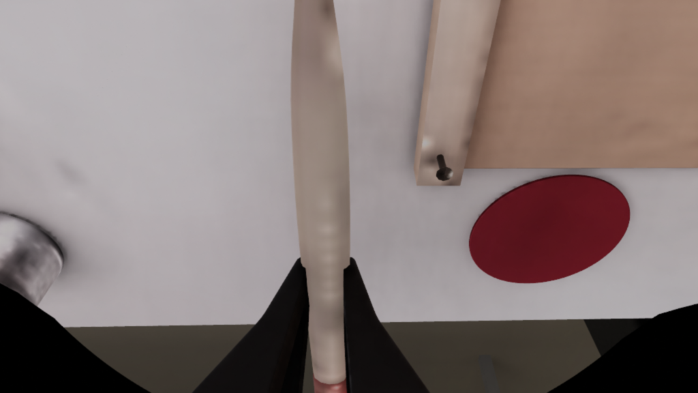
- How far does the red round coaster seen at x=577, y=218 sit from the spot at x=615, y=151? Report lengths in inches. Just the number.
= 1.9
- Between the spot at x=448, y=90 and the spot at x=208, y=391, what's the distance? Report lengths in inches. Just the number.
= 5.3
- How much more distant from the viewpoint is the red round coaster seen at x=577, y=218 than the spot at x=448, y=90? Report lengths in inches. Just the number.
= 2.7
